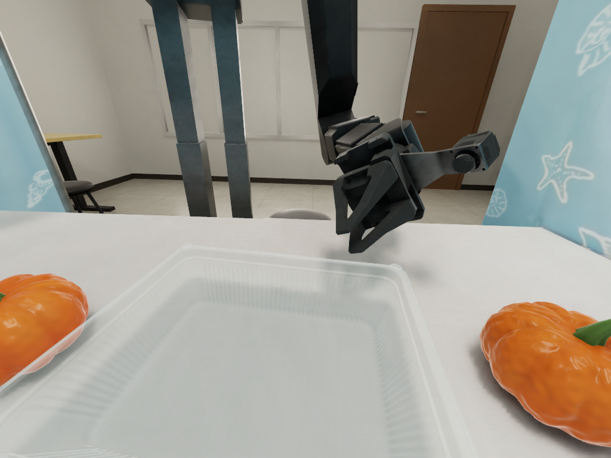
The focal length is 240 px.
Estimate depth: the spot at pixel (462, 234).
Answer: I'd estimate 40.4cm.
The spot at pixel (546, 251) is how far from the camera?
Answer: I'd say 35.6cm.
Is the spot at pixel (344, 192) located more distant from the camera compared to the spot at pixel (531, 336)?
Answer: Yes
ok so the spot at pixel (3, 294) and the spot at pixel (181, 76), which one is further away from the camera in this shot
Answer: The spot at pixel (181, 76), it's more distant.
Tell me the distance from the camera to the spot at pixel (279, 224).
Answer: I'd say 42.5cm.
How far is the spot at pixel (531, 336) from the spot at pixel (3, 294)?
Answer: They're about 36.2cm apart.
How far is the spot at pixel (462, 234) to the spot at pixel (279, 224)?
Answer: Close to 31.6cm.
